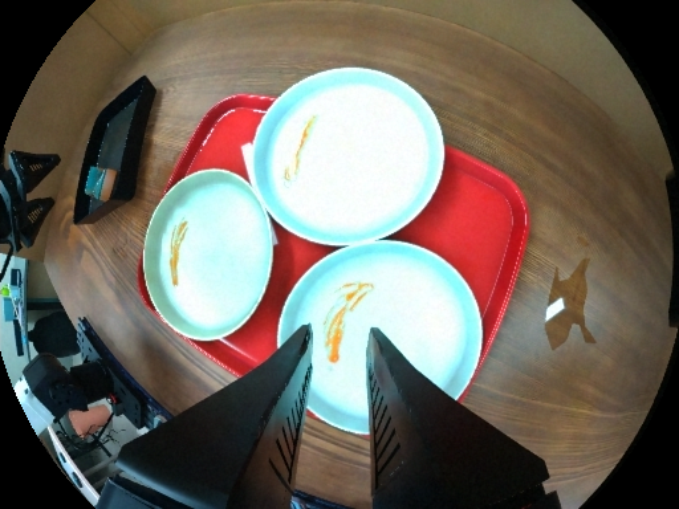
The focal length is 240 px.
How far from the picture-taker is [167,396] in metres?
0.241

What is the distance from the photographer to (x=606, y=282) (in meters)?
0.183

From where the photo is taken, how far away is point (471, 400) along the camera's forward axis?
19.9cm

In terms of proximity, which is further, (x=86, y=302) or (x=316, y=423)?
(x=86, y=302)

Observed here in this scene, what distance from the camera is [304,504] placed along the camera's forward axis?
18.3 cm

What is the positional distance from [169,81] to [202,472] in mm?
551

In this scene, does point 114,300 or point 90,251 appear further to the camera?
point 90,251

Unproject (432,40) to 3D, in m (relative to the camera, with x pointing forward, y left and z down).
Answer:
(0.243, -0.139, -0.319)

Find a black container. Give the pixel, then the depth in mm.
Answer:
[125,113], 302 mm

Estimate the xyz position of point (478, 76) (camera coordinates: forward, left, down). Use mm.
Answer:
(230, -189, -243)

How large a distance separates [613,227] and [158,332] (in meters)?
0.656

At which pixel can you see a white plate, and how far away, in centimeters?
(186, 243), 24.6 centimeters

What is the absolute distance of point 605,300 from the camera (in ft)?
0.596

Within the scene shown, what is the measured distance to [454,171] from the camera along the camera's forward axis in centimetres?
22.1

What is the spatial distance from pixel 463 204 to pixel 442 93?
148 mm

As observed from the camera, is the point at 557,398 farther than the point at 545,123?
No

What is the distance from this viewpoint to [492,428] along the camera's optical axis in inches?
1.22

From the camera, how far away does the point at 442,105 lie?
232 millimetres

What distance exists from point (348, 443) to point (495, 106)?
0.438 m
